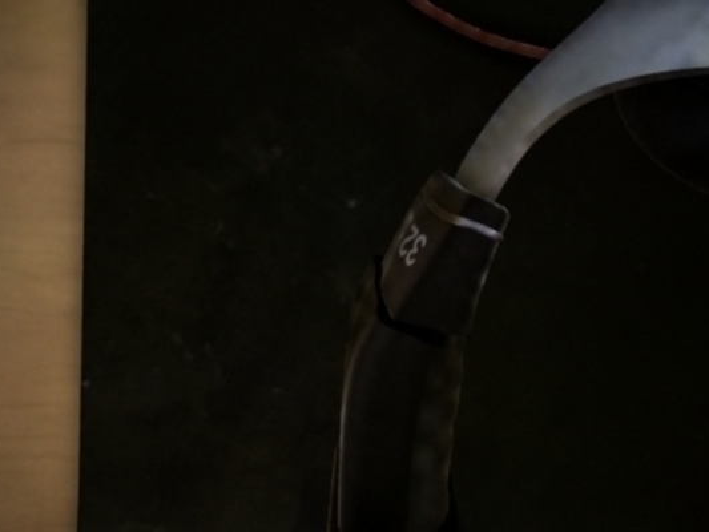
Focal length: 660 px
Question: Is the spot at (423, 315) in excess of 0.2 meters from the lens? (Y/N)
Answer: N

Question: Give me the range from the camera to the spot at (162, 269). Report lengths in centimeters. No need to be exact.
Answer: 26 centimeters from the camera.

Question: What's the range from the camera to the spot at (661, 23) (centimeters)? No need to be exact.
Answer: 9 centimeters, roughly.

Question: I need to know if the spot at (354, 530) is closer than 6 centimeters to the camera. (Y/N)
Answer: N

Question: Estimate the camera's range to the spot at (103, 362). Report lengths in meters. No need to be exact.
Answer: Estimated at 0.27 meters.

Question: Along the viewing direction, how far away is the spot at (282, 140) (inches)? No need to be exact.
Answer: About 10 inches.

